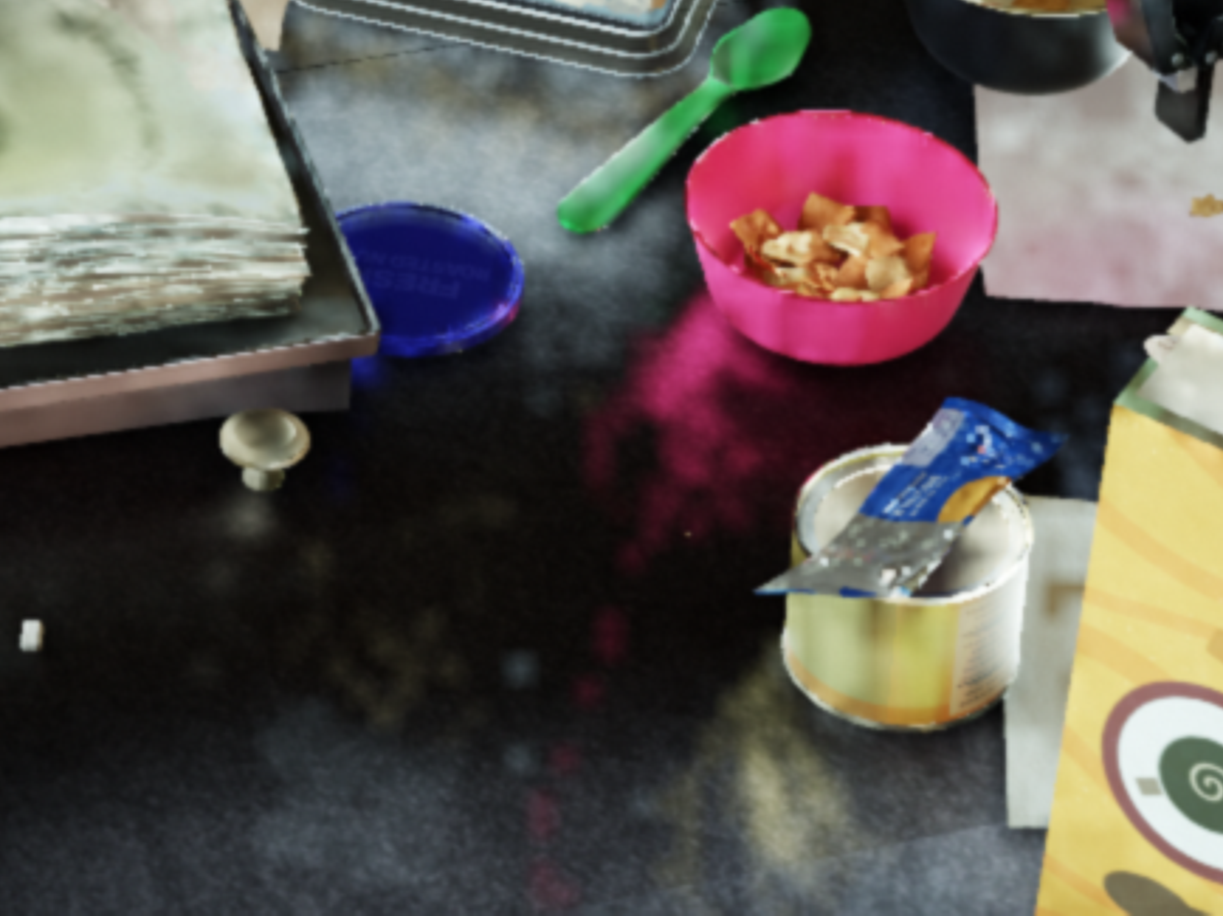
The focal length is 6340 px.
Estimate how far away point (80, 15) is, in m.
2.380
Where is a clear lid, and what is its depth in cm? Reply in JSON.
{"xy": [432, 9], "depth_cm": 253.2}
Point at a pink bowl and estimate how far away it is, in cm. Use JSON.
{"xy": [801, 190], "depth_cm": 244.6}
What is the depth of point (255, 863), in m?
2.151
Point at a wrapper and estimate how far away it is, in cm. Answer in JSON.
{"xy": [948, 497], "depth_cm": 221.5}
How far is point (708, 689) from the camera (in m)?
2.238
